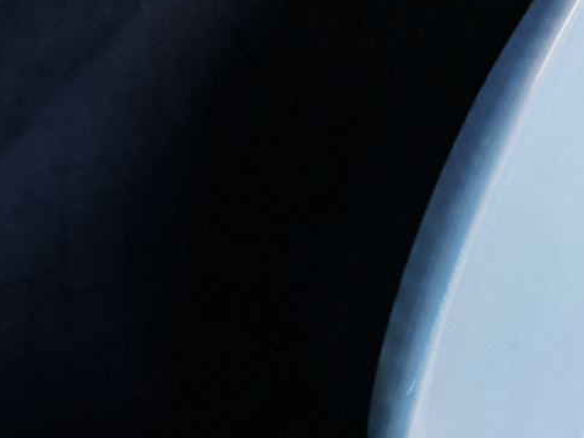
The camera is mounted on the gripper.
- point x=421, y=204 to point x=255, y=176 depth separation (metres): 0.030
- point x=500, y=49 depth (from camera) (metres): 0.126
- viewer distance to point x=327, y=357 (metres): 0.112
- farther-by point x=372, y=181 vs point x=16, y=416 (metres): 0.031
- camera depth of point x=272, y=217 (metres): 0.094
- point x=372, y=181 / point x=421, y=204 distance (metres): 0.016
